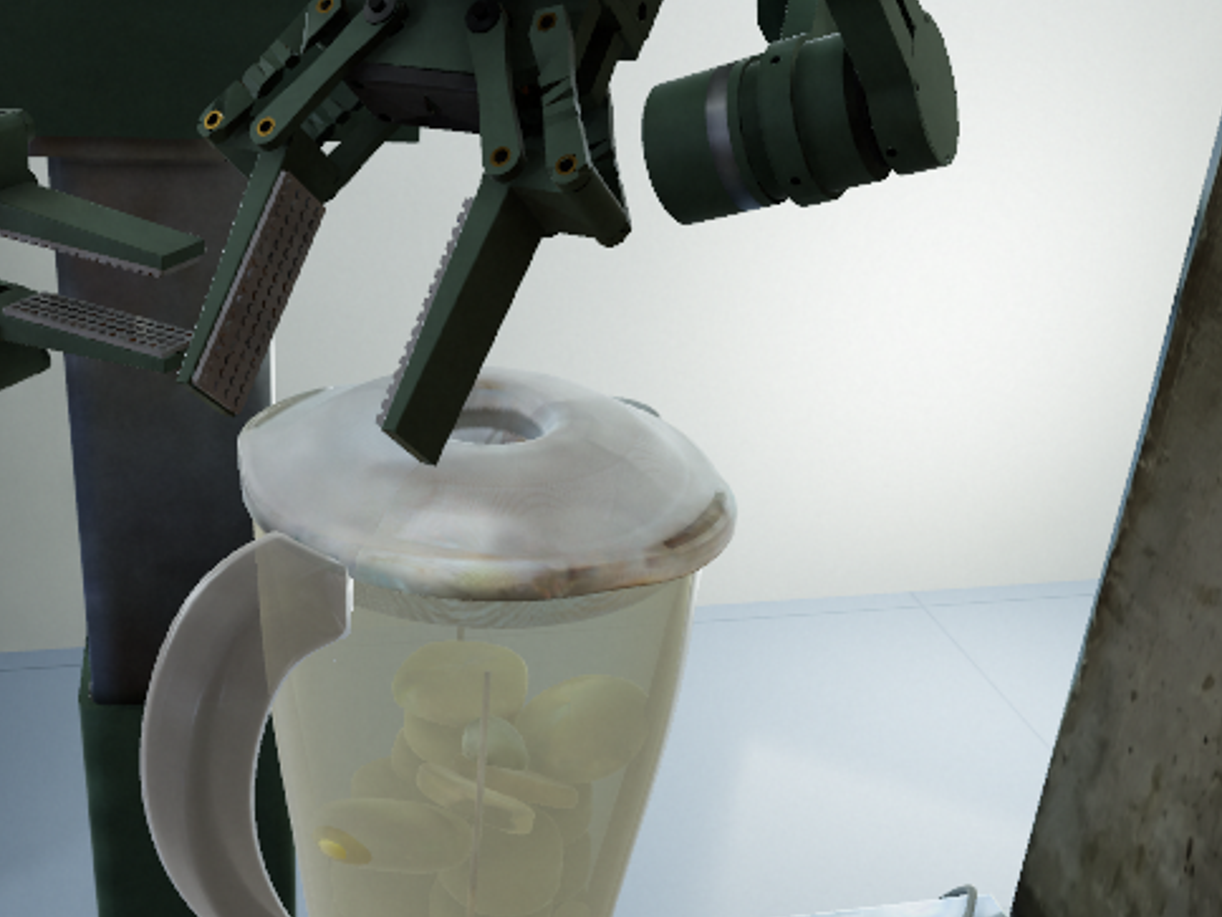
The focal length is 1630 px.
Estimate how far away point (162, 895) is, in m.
1.187
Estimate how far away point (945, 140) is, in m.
0.735
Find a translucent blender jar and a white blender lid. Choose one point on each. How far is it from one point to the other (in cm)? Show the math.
Translucent blender jar: pixel (511, 822), depth ≈ 49.3 cm
White blender lid: pixel (541, 458), depth ≈ 47.3 cm
Difference across the image ≈ 10.8 cm
Depth difference = 49.3 - 47.3 = 2.0 cm
Straight-line distance = √(difference across the image² + depth difference²) = √(10.8² + 2.0²) = 11.0 cm
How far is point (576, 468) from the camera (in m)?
0.472
